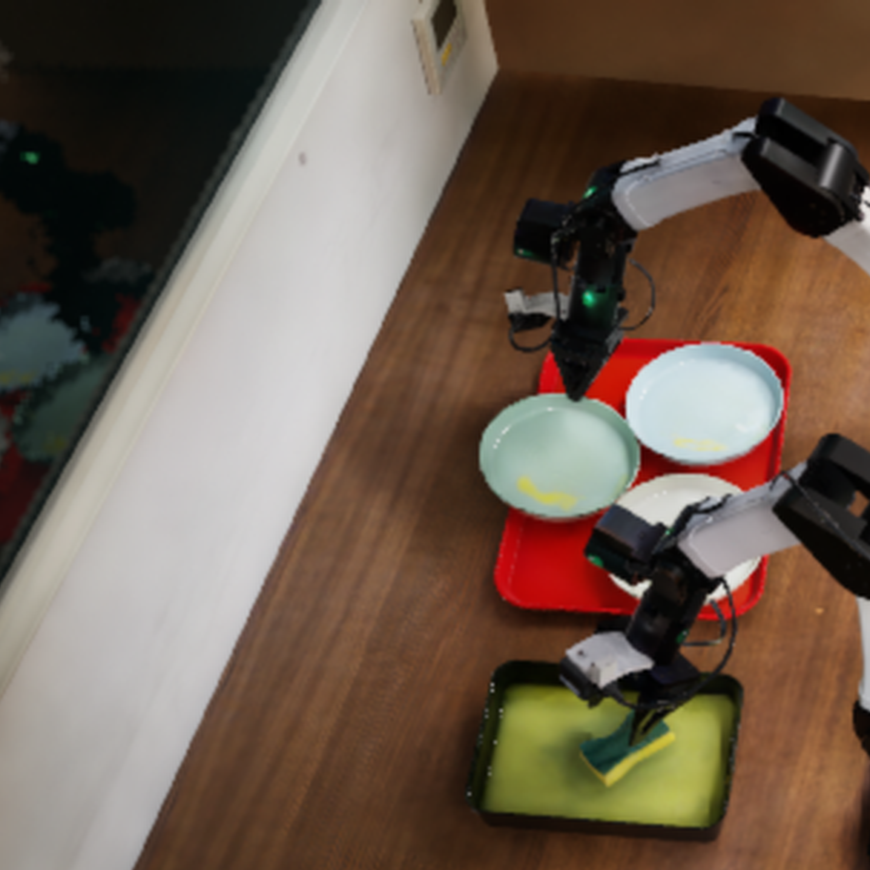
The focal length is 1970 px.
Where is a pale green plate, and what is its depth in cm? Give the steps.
Pixel: (524, 460)
Edges: (480, 457), (640, 457)
Apparent span = 640 - 480 = 160 px
True span ≈ 18.5 cm
Distance from the camera = focal length * true span / apparent span = 1970 * 18.5 / 160 = 227.8 cm
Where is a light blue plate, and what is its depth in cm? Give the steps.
Pixel: (739, 389)
Edges: (625, 404), (780, 404)
Apparent span = 780 - 625 = 155 px
True span ≈ 18.2 cm
Distance from the camera = focal length * true span / apparent span = 1970 * 18.2 / 155 = 231.3 cm
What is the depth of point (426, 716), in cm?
209.7
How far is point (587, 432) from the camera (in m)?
2.309
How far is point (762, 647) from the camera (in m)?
2.108
